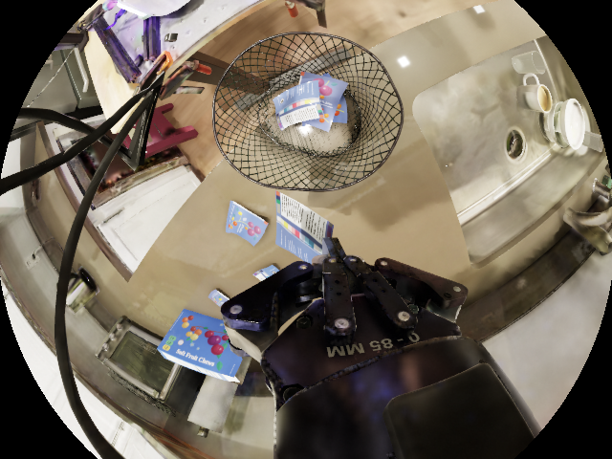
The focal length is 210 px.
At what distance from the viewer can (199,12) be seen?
0.200 m

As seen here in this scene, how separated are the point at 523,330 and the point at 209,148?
1.671 meters

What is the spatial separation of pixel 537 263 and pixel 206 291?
0.901 meters

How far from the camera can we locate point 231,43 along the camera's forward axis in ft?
2.879

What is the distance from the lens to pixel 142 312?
0.668 metres

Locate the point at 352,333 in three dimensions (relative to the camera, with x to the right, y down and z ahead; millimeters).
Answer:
(16, 36, 67)

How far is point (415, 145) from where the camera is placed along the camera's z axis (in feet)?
0.915

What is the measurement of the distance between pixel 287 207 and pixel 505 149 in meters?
0.685

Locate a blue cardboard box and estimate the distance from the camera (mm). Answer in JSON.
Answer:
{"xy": [207, 354], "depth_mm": 436}

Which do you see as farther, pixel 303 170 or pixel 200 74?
pixel 200 74

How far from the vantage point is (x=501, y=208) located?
42.2cm

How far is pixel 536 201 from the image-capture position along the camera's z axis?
329 millimetres

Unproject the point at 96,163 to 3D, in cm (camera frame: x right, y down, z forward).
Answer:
(-99.9, -31.6, 62.8)

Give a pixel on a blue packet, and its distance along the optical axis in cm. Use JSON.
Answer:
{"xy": [307, 96], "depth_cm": 24.2}

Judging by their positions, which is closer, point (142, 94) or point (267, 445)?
point (142, 94)

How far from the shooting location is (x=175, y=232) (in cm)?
42.1

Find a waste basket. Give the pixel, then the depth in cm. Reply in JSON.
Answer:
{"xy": [335, 36], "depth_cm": 14.8}

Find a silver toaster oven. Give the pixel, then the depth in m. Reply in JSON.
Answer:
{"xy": [170, 381], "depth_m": 0.572}

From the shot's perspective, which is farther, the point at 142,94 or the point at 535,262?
the point at 535,262

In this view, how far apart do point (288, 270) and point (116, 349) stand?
1.104 meters

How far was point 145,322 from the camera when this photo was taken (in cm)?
71.5
